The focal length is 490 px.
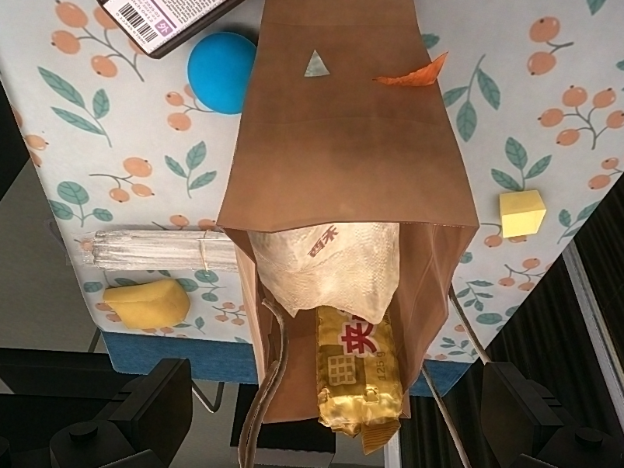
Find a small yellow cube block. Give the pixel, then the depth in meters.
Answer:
[518,204], 0.502 meters

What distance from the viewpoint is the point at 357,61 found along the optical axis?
283 millimetres

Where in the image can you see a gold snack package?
(371,395)

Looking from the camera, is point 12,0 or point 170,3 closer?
point 170,3

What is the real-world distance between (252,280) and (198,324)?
52.2 centimetres

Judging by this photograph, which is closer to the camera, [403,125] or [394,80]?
[403,125]

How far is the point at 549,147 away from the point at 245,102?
0.345 meters

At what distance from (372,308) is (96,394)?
1440 millimetres

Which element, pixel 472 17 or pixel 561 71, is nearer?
pixel 472 17

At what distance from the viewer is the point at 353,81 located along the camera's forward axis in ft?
0.881

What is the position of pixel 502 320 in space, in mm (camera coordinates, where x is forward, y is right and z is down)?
(693, 275, 125)

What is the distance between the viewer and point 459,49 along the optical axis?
408 millimetres

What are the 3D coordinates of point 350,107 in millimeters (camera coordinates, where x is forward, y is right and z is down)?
(248, 20, -63)

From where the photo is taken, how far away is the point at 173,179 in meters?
0.531

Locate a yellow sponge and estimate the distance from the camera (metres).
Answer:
[162, 295], 0.640 metres

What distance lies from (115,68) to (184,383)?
37.9 cm

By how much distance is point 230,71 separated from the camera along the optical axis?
0.372 m

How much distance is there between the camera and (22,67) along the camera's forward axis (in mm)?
446

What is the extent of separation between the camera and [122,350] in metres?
0.809

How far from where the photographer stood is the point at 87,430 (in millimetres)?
99

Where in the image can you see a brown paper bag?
(358,163)
